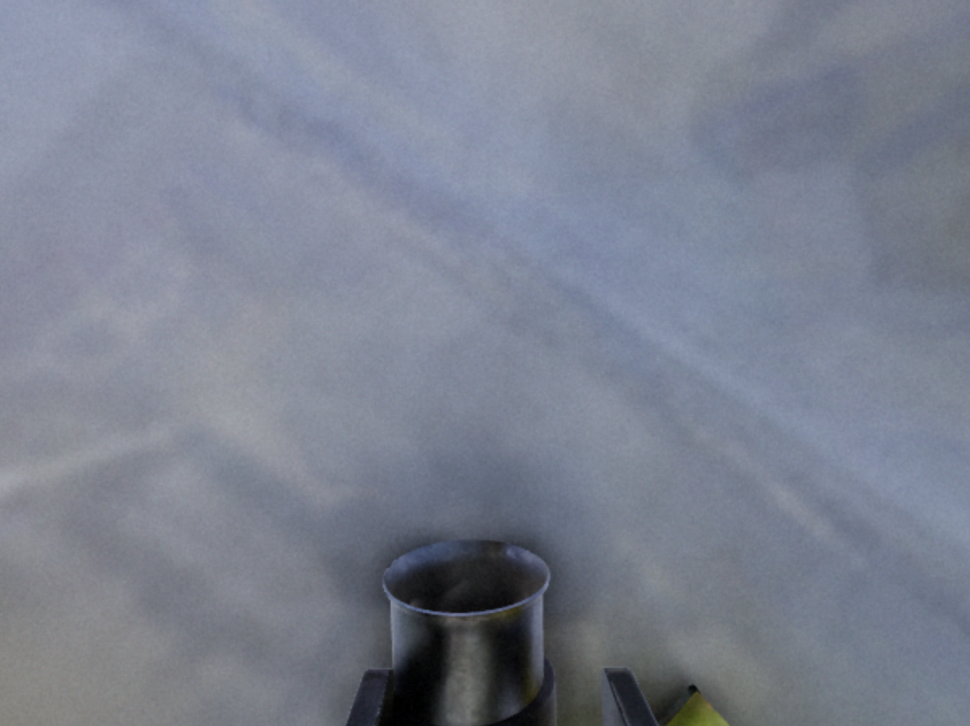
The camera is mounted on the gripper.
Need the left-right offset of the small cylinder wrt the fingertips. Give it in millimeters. Roughly 12 mm left for the small cylinder.
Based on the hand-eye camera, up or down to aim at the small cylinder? Nudge it up.
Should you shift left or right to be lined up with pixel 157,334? Left, that's it.
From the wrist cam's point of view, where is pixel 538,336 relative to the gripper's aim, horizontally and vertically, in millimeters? About 15 mm right and 88 mm up.
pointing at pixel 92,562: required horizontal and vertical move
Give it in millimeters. Jog 114 mm left and 24 mm up.
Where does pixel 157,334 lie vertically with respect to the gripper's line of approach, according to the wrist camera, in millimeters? You need 88 mm up.
